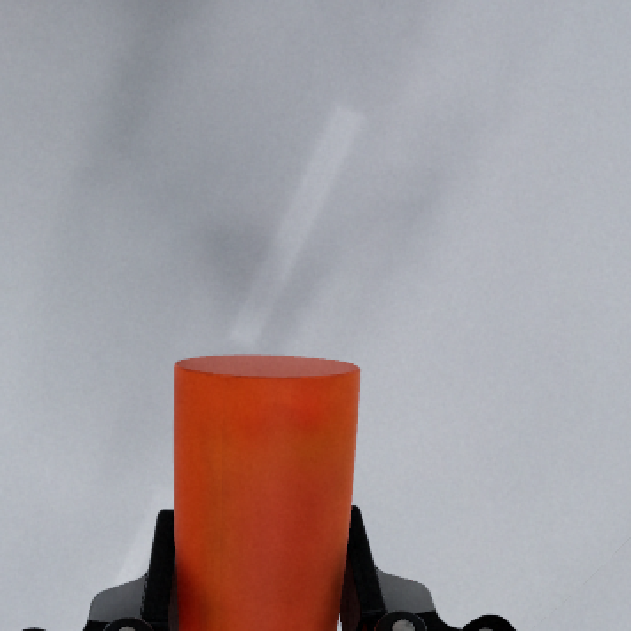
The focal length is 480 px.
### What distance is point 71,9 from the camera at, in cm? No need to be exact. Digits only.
16

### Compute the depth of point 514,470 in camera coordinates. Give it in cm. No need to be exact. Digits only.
28

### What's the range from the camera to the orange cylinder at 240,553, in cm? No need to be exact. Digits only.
10

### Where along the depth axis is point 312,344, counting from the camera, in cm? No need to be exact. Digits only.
23

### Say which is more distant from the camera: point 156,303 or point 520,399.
point 520,399

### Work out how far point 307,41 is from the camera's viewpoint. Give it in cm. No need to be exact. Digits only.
17

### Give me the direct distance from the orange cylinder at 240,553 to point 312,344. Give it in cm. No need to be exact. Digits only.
14

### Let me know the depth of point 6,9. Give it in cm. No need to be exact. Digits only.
15

